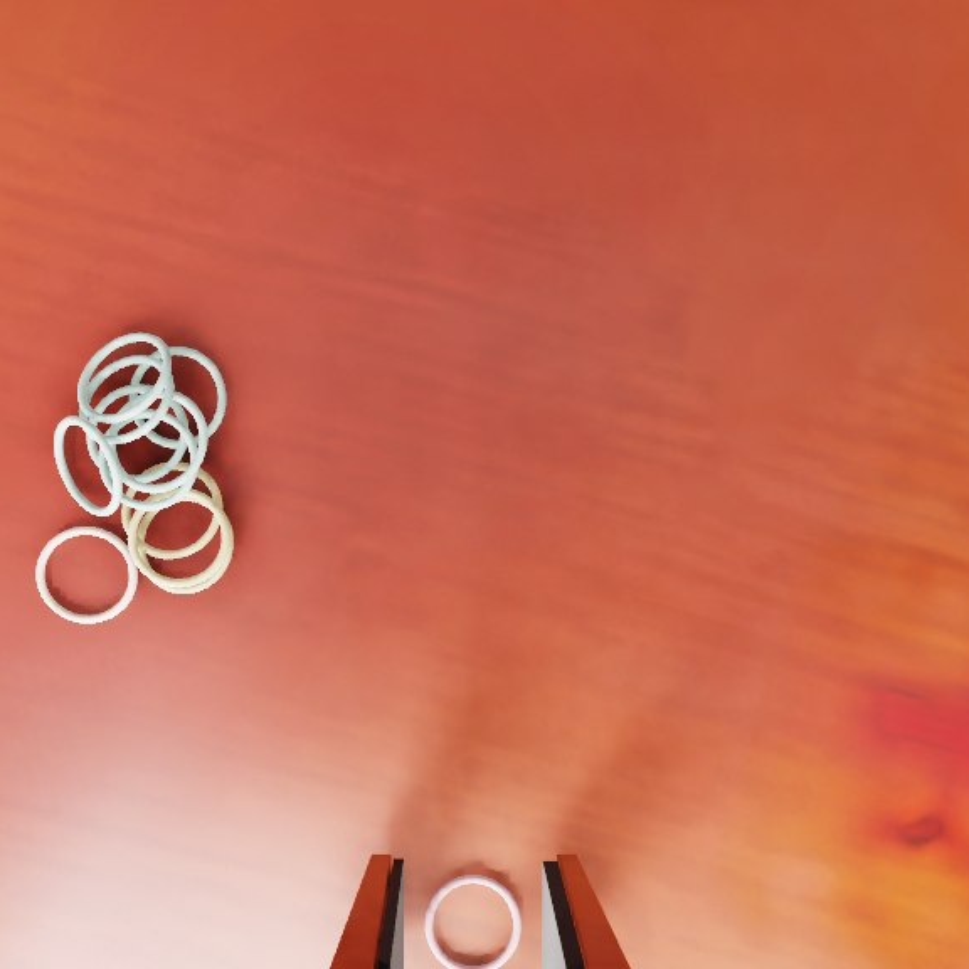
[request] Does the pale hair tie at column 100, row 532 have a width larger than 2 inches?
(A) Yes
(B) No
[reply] (B)
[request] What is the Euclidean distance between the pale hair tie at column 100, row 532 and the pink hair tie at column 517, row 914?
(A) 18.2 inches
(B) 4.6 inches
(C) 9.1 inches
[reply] (B)
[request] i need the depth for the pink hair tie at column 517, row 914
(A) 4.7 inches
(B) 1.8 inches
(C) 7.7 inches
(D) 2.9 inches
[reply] (C)
